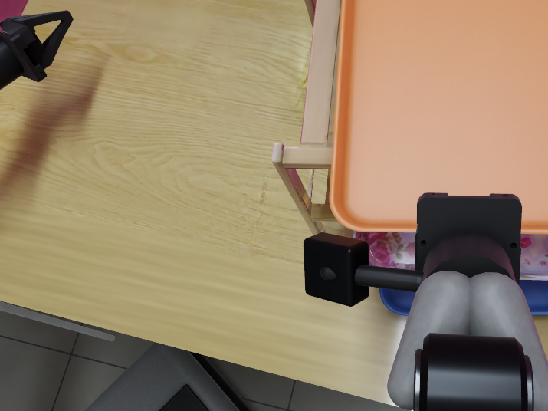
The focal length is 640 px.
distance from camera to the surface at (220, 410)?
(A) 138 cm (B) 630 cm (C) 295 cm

A

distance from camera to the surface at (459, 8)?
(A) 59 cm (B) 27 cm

A

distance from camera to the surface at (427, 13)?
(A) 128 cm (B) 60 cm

B

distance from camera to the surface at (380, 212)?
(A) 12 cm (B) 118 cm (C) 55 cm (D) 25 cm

C

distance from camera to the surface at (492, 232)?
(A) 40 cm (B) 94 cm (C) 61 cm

A

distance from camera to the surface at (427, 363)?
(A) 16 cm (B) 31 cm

B

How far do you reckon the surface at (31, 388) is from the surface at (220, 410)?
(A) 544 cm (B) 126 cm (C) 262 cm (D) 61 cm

D

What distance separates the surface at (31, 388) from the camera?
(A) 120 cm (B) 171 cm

B

